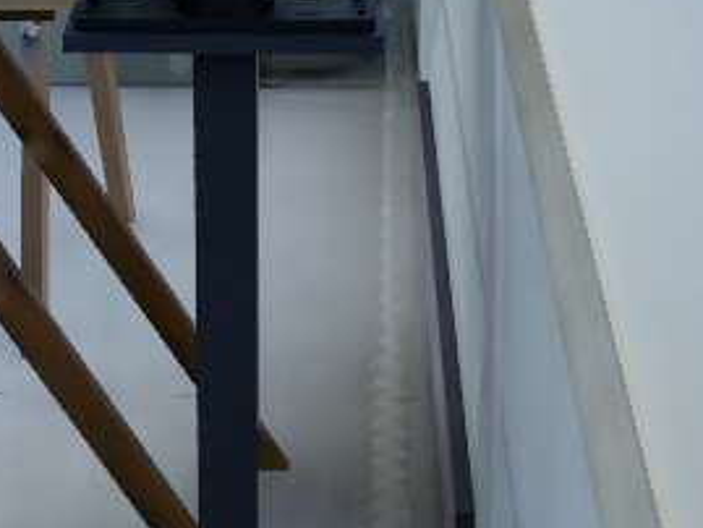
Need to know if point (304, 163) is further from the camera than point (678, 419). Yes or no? yes
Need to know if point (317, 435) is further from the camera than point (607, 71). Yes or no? yes
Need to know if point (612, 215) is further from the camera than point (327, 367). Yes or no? no
